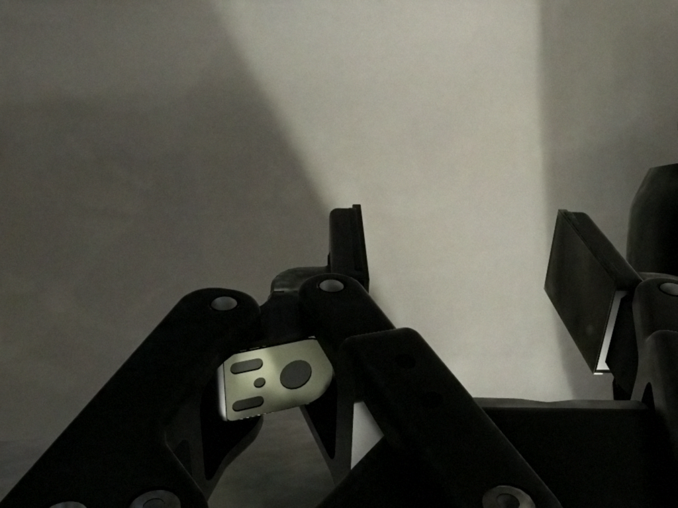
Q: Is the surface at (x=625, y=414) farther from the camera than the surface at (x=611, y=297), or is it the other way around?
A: the surface at (x=611, y=297)
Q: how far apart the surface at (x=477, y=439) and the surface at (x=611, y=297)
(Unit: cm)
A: 6.5 cm
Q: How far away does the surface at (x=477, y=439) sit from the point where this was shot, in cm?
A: 8.1 cm
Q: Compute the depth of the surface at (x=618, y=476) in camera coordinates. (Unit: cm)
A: 8.5 cm
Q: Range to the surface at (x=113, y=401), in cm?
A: 9.3 cm
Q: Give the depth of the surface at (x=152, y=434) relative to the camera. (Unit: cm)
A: 8.7 cm
